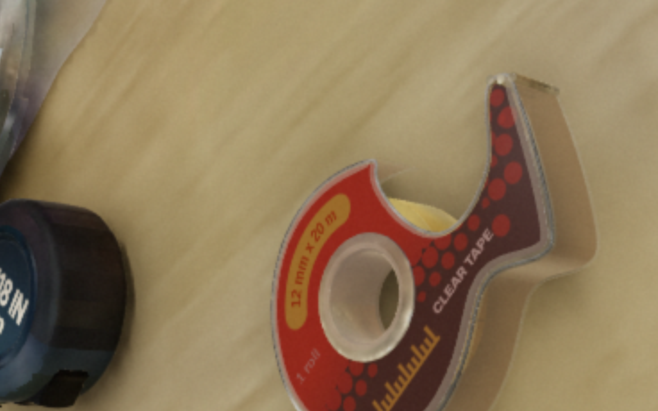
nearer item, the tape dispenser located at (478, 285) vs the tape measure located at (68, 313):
The tape dispenser
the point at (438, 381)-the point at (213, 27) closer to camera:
The point at (438, 381)
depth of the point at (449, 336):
27.1 centimetres
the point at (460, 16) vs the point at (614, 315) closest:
The point at (614, 315)
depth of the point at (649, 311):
25.7 centimetres
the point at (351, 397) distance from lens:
28.9 centimetres
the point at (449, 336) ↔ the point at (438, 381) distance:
1.0 centimetres
